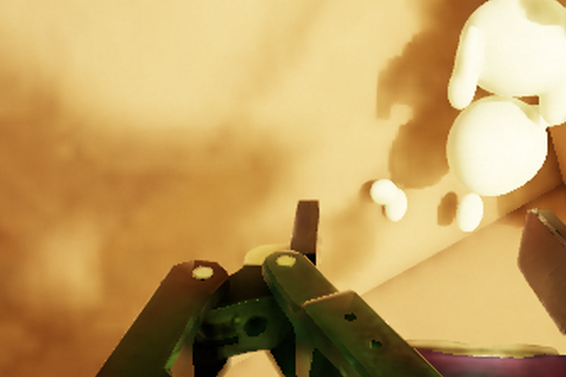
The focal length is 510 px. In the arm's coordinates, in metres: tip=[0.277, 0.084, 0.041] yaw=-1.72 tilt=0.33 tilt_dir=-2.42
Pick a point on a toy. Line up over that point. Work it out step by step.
Toy: pixel (500, 31)
Going straight down, the gripper lands at: (340, 102)
Error right in the image ≈ 0.040 m
Error up in the image ≈ 0.052 m
Image right, in the arm's axes = (cos(yaw), sin(yaw)) = (cos(-1.72), sin(-1.72)) = (-0.149, -0.989)
Image up, in the arm's axes = (-sin(yaw), cos(yaw)) = (0.989, -0.149)
Move = error right * image right + error up * image up = 0.040 * (-0.149, -0.989) + 0.052 * (0.989, -0.149) = (0.045, -0.047) m
Goal = tip + move = (0.277, 0.084) + (0.045, -0.047) = (0.322, 0.037) m
Length of the move = sqrt(0.045^2 + (-0.047)^2) = 0.065 m
Already lined up (within 0.02 m)? 0.065 >= 0.02, so no
